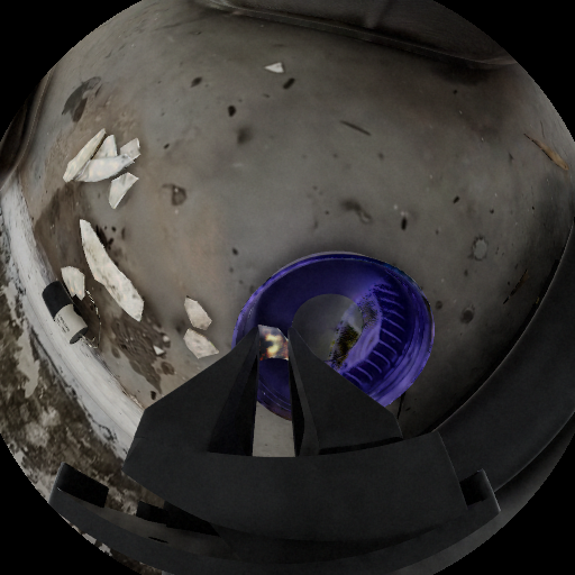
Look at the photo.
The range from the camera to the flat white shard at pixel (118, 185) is 0.11 m.
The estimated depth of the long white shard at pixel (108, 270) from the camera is 0.13 m.
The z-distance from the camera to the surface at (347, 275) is 0.12 m.
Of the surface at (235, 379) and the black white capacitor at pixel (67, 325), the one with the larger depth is the black white capacitor at pixel (67, 325).
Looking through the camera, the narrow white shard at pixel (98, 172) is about 0.11 m away.
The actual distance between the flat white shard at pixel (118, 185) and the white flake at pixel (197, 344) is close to 0.13 m.
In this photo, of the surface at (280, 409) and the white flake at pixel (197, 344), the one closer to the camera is the surface at (280, 409).
